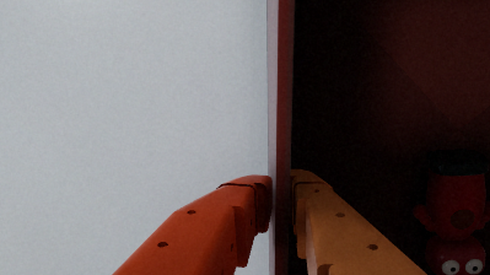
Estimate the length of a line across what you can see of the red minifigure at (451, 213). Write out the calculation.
Physical size ≈ 2.2 cm
Edges: (415, 205), (485, 222)
Size in the image = sqrt((485 - 415)^2 + (222 - 205)^2) = 72 px
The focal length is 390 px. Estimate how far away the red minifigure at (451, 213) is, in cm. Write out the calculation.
Depth = focal length * physical size / size in the image = 390 * 2.2 / 72 = 11.9 cm
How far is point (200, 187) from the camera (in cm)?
14.4
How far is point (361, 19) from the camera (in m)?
0.112
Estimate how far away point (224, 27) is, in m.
0.124
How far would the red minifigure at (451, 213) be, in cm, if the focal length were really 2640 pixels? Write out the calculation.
Depth = focal length * physical size / size in the image = 2640 * 2.2 / 72 = 80.7 cm
